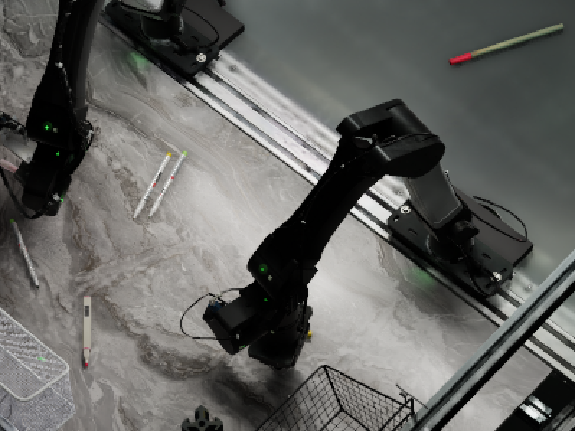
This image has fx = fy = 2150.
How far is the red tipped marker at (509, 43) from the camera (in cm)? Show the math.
True size ≈ 19.5 cm
Edge pixels: (449, 62), (563, 26)
Apparent size = √((563 - 449)² + (62 - 26)²) = 120 px
Distance from the camera = focal length · true size / apparent size = 2150 · 19.5 / 120 = 349.4 cm
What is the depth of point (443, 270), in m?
3.228
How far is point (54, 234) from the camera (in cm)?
329.4
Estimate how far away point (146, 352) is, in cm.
318.6
